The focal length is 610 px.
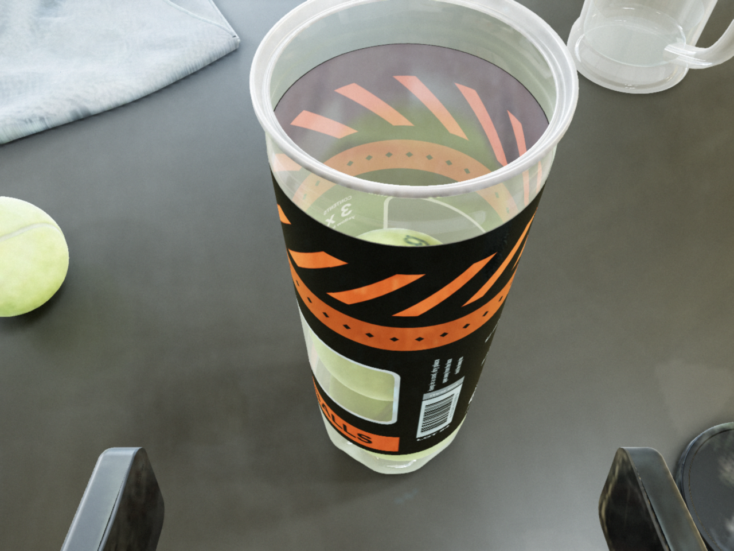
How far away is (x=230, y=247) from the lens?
383 mm

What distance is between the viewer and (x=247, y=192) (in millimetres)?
408

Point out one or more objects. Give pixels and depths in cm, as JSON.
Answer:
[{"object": "tennis ball can", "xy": [439, 174], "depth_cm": 22.0}]

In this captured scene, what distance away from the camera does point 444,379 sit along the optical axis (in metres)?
0.205

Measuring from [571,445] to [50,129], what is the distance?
0.407m

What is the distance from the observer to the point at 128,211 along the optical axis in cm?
40.0

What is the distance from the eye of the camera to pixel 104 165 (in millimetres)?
424

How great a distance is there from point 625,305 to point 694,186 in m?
0.113

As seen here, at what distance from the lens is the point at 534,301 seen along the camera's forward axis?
1.178 ft

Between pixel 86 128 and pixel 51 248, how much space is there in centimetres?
14.9

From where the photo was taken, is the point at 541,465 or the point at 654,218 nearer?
the point at 541,465

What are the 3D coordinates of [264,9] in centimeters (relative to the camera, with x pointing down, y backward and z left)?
(-22.7, -52.3, 8.8)

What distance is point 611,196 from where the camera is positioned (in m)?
0.403

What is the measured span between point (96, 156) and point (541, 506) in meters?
0.362

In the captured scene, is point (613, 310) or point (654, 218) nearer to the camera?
point (613, 310)

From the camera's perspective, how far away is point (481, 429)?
12.47 inches

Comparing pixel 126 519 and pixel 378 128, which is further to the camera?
pixel 378 128

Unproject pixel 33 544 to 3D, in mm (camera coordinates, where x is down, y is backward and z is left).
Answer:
(127, -288, 157)
